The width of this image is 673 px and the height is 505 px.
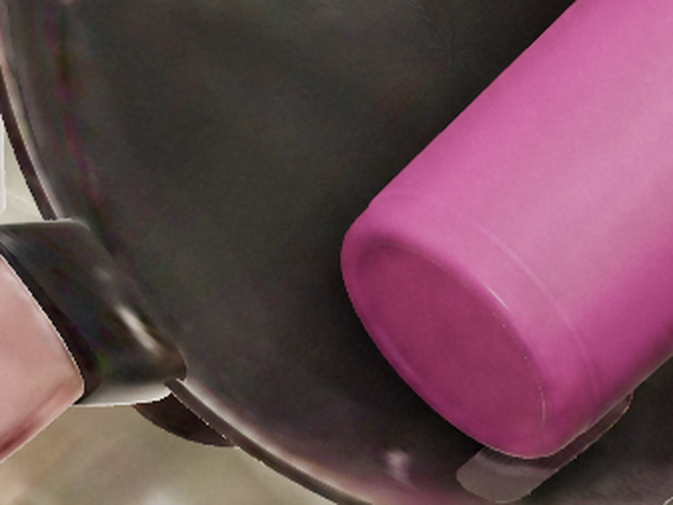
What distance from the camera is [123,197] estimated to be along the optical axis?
875mm

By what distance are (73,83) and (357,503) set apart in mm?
113

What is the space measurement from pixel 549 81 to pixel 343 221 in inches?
2.46

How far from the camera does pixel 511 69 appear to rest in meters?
0.873

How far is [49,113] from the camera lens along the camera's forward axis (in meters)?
0.867

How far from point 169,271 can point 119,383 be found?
0.201 feet

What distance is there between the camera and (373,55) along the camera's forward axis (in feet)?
2.978

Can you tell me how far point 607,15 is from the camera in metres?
0.868

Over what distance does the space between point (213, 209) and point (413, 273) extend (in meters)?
0.053

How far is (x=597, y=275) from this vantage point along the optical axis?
83.8cm

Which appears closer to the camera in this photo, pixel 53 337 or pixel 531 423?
pixel 53 337

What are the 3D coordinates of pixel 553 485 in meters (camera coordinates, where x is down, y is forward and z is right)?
(0.050, 0.885, 0.046)

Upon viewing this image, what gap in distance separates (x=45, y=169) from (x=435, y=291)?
83mm

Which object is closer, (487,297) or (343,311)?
(487,297)

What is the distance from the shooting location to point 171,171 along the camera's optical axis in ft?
2.892

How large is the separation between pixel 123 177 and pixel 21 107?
41mm

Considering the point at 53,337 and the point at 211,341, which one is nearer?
the point at 53,337

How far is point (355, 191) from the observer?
2.942 ft

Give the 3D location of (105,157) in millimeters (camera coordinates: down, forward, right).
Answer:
(-20, 876, -49)

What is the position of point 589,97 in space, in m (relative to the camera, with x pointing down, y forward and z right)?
(-0.032, 0.852, 0.052)

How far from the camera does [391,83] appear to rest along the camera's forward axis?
907mm
